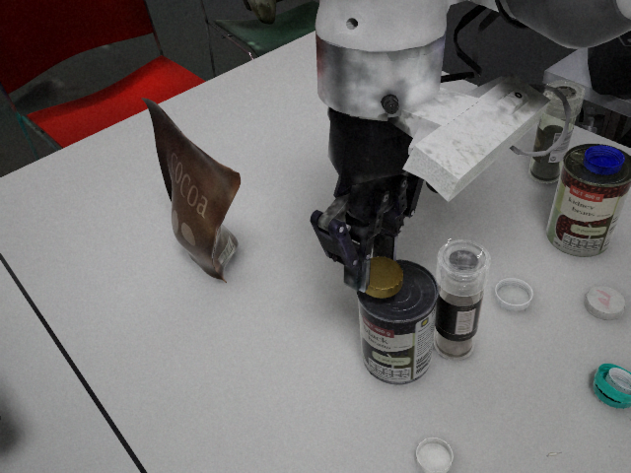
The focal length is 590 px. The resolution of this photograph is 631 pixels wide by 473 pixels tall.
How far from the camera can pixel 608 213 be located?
643mm

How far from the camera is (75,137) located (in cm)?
149.8

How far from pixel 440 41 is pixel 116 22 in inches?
62.34

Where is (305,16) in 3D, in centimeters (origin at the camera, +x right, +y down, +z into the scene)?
(-3.3, -70.7, 188.0)

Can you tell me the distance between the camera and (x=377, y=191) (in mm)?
455

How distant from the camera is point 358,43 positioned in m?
0.364

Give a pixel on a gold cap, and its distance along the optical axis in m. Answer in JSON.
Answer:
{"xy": [389, 272], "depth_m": 0.525}

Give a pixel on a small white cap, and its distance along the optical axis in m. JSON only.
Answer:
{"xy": [429, 459], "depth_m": 0.532}

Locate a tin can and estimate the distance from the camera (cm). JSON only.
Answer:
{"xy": [595, 208], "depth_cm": 63.8}

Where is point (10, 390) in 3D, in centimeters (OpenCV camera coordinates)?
(-32.8, 16.6, 62.9)

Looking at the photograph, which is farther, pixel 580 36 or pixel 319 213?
pixel 319 213

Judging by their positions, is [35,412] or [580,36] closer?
[580,36]

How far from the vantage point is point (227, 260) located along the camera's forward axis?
2.341ft

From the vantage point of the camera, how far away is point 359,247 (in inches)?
19.02

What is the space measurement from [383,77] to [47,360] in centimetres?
50.3

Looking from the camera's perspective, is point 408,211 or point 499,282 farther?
point 499,282

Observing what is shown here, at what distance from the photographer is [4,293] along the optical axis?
0.735 m

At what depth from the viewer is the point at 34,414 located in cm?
60.5

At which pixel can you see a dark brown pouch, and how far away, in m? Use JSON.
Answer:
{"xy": [199, 210], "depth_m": 0.641}

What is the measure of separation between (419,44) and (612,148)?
0.382 metres

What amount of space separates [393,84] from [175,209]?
375 mm
